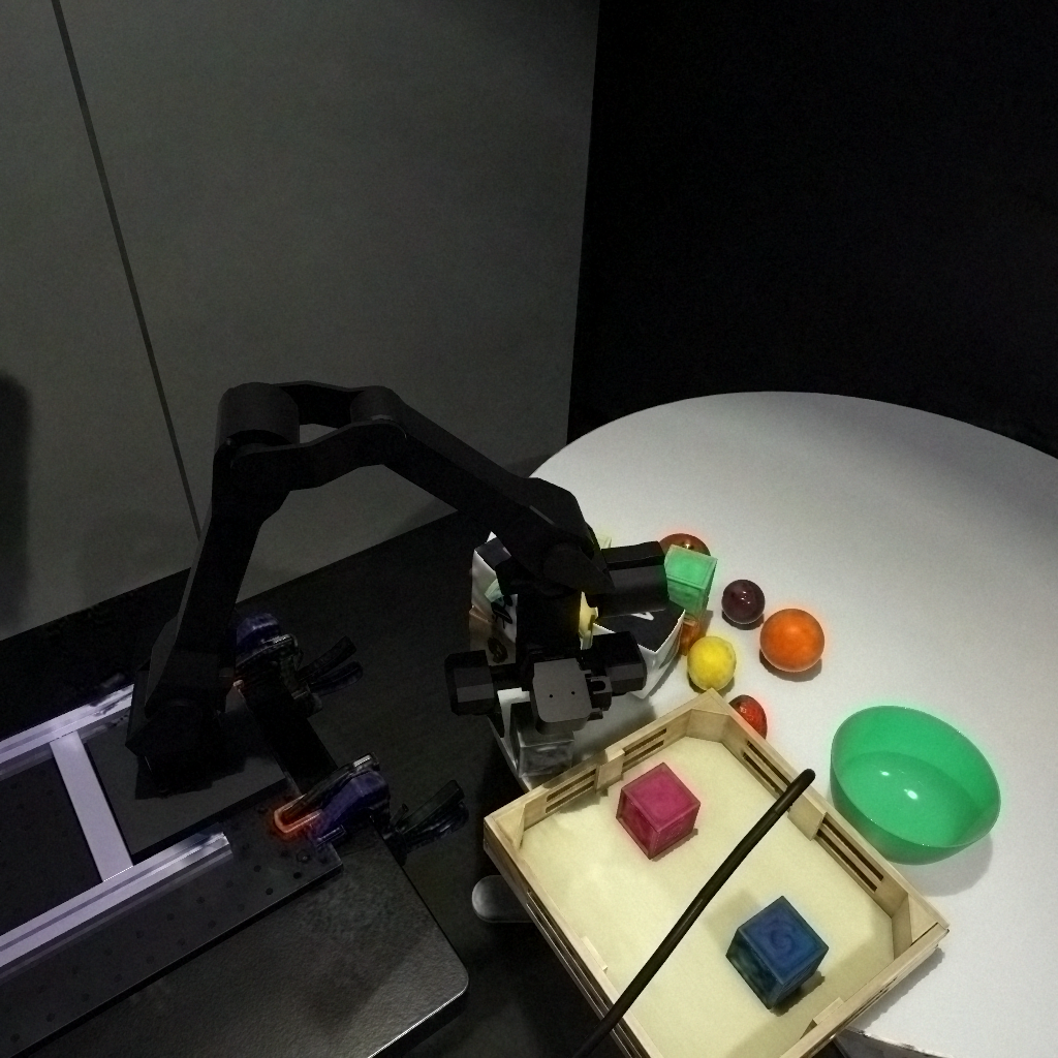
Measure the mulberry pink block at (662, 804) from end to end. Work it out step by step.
Real size: about 7.4 cm
Endpoints: (628, 833), (685, 786)
Size in pixels = sqrt((685 - 628)^2 + (833 - 786)^2) = 74 px
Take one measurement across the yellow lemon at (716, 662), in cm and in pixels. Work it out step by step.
Real size: about 5.3 cm
Endpoints: (687, 662), (736, 662)
Size in pixels = 736 - 687 = 49 px
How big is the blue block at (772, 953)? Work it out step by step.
Real size: about 7.4 cm
Endpoints: (743, 977), (809, 924)
Size in pixels = sqrt((809 - 743)^2 + (977 - 924)^2) = 85 px
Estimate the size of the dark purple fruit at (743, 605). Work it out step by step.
Real size: about 5.2 cm
Endpoints: (743, 579), (743, 623)
Size in pixels = 623 - 579 = 44 px
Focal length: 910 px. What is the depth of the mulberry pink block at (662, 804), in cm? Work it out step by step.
Depth = focal length * real size / size in pixels = 910 * 7.4 / 74 = 91.0 cm
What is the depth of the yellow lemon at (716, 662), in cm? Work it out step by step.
Depth = focal length * real size / size in pixels = 910 * 5.3 / 49 = 98.4 cm
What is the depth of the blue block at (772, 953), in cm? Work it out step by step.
Depth = focal length * real size / size in pixels = 910 * 7.4 / 85 = 79.2 cm
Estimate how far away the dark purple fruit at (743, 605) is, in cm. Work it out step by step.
Depth = focal length * real size / size in pixels = 910 * 5.2 / 44 = 107.5 cm
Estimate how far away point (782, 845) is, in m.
0.874
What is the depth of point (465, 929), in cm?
155.6
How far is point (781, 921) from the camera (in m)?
0.765
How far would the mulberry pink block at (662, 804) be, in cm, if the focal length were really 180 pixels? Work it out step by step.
Depth = focal length * real size / size in pixels = 180 * 7.4 / 74 = 18.0 cm
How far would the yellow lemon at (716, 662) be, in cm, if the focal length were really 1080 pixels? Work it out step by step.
Depth = focal length * real size / size in pixels = 1080 * 5.3 / 49 = 116.8 cm
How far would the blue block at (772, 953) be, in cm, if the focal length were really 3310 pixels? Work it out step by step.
Depth = focal length * real size / size in pixels = 3310 * 7.4 / 85 = 288.2 cm
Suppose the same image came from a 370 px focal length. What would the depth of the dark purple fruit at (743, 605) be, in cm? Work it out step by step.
Depth = focal length * real size / size in pixels = 370 * 5.2 / 44 = 43.7 cm
